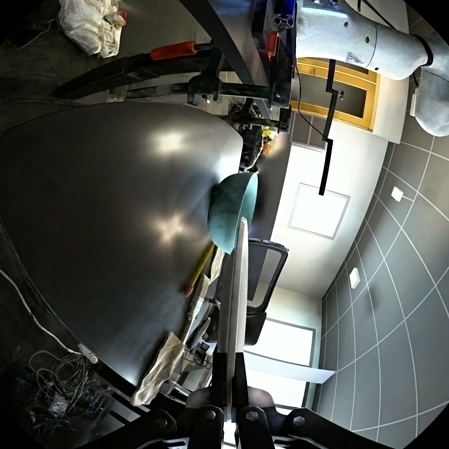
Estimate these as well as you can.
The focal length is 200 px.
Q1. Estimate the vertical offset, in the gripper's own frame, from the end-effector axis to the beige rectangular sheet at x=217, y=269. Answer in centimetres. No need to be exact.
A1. 11 cm down

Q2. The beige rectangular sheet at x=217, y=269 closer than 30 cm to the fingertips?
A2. no

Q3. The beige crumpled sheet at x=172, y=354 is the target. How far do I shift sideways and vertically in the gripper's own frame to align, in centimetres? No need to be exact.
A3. 10 cm to the left; 21 cm down

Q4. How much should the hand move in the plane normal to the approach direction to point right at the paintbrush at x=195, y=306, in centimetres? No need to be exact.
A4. 7 cm to the left; 14 cm down

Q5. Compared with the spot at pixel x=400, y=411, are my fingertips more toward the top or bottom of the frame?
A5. top

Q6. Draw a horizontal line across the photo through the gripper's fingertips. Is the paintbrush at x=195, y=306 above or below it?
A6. above

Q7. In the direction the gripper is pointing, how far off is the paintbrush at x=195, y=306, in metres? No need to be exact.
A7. 0.28 m

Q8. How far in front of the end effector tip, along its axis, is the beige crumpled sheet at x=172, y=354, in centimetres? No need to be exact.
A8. 19 cm

